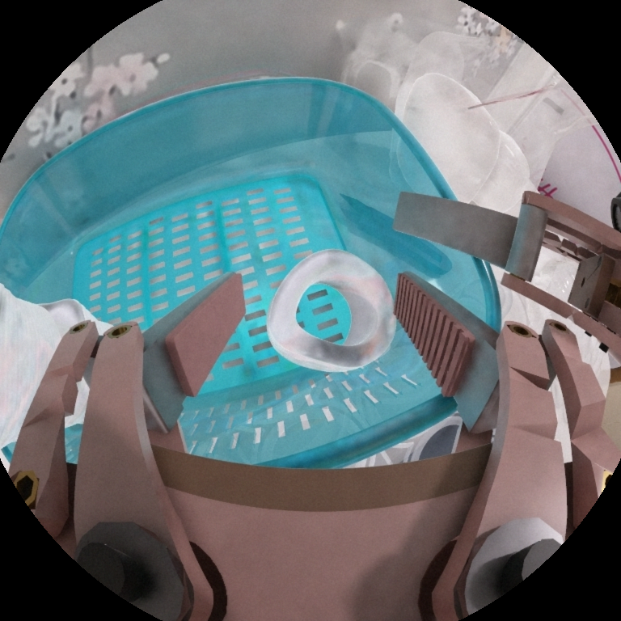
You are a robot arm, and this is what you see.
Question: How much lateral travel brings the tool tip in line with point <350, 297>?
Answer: 2.0 cm to the right

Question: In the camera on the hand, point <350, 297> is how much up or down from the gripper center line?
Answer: 1.7 cm down

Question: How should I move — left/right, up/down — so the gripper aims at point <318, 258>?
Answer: 0.1 cm to the left; 1.0 cm up

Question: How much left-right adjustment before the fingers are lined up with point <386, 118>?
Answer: 4.1 cm to the right

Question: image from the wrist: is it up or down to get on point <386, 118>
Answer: Up

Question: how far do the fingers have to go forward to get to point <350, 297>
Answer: Roughly 3.1 cm

